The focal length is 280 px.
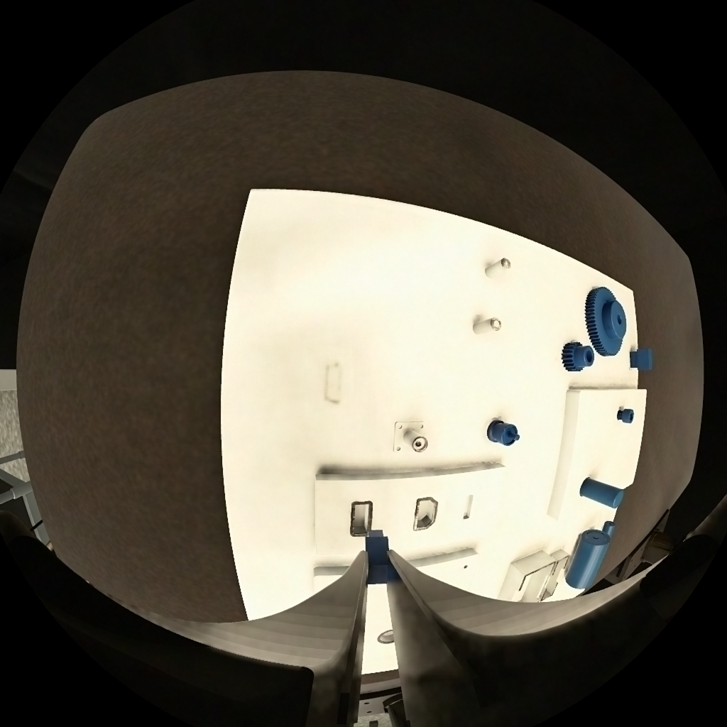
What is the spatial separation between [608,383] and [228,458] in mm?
305

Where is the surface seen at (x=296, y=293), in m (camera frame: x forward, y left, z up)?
(0.138, 0.035, 0.036)

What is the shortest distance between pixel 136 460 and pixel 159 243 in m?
0.136

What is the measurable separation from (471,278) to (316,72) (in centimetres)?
24.2

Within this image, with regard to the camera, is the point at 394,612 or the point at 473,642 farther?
the point at 394,612

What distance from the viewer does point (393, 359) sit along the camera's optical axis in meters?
0.146

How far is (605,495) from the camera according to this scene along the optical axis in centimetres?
13.2

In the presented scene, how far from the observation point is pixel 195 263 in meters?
0.133

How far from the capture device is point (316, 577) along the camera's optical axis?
126 millimetres

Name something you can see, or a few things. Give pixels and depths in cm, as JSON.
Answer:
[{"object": "large blue gear", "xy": [604, 302], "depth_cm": 17.2}, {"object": "blue cylindrical peg", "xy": [594, 493], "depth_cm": 14.3}, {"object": "blue stepped cylinder", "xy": [503, 436], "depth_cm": 14.1}, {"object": "thick blue cylinder", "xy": [576, 578], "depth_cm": 15.4}, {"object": "small blue gear", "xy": [576, 358], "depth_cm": 15.8}]

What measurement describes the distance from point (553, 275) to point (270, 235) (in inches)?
7.95

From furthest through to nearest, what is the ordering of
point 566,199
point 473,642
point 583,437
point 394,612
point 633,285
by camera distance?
point 633,285
point 566,199
point 583,437
point 394,612
point 473,642

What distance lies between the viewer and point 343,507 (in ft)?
0.428

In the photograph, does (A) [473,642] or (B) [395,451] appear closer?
(A) [473,642]

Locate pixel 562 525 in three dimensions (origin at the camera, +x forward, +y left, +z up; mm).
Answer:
(172, -179, -146)

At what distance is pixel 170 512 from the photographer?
12.5 centimetres

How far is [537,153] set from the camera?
18.9 cm

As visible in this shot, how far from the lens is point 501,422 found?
0.154 meters
